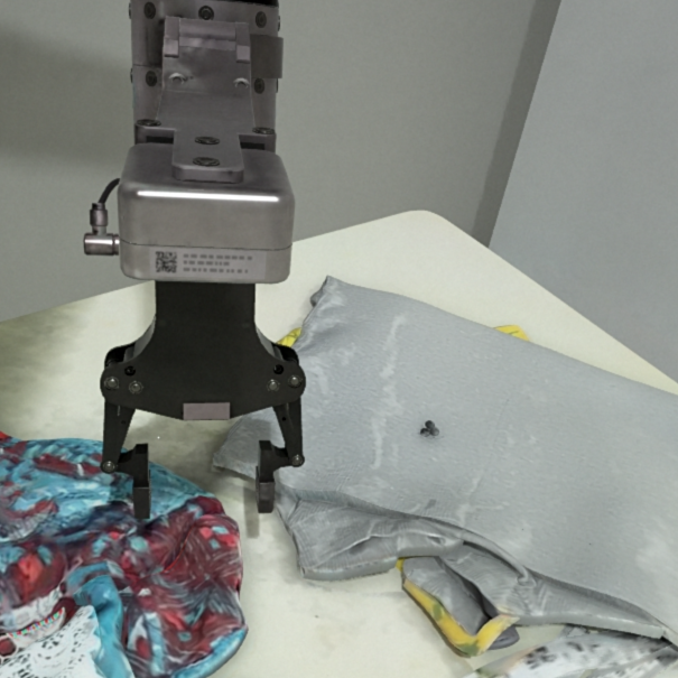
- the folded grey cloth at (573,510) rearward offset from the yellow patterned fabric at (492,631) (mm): 79
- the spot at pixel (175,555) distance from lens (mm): 437
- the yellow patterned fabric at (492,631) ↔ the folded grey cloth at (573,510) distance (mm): 112
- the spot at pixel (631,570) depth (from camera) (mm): 448
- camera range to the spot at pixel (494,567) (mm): 440
